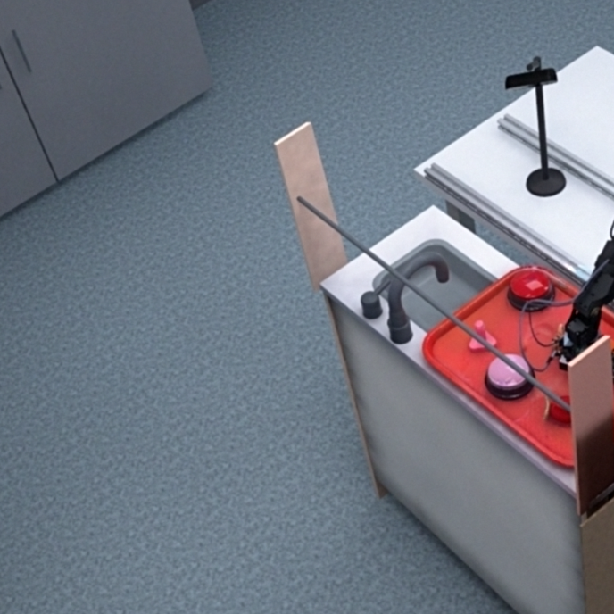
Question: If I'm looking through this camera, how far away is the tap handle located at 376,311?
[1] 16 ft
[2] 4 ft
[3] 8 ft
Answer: 3

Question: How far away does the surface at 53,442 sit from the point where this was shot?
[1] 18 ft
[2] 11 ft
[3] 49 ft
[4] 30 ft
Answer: 2

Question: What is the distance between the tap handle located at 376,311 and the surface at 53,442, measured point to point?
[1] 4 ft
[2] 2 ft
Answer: 1

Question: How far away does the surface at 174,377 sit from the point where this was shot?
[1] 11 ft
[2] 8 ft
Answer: 1

